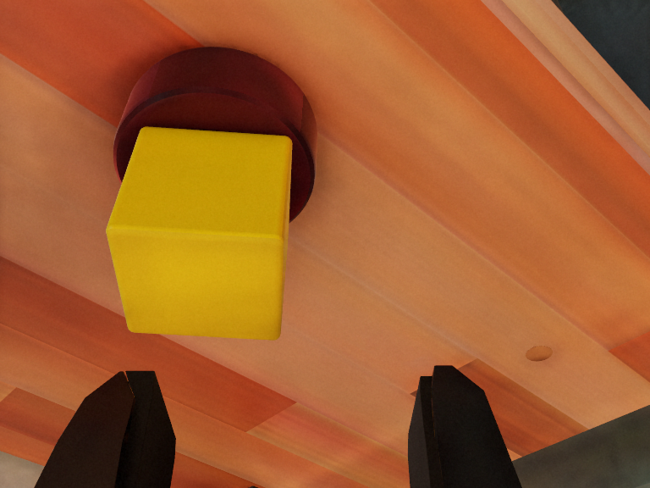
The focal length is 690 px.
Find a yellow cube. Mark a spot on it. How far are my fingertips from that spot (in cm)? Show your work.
Where the fingertips would meet: at (291, 401), depth ≈ 12.6 cm
Yellow cube: at (212, 217), depth ≈ 11.6 cm
Ahead = object depth − fingertip depth = 11.6 − 12.6 = -1.0 cm
Right of the fingertips ≈ -1.3 cm
Down from the fingertips ≈ -3.3 cm
Straight-line distance = √(ahead² + right² + down²) = √((-1.0)² + (-1.3)² + (-3.3)²) = 3.7 cm
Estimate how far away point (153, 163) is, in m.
0.125
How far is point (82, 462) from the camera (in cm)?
10.2
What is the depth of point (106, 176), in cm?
16.6
